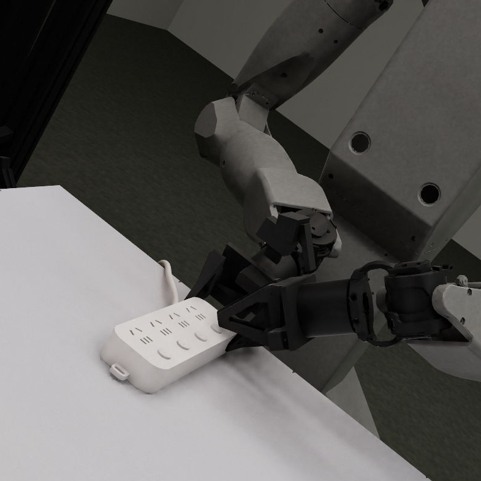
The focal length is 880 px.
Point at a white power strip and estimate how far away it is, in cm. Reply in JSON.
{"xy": [128, 353], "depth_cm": 82.3}
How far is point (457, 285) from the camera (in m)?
0.878
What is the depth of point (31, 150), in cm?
214.8
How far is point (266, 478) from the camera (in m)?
0.827
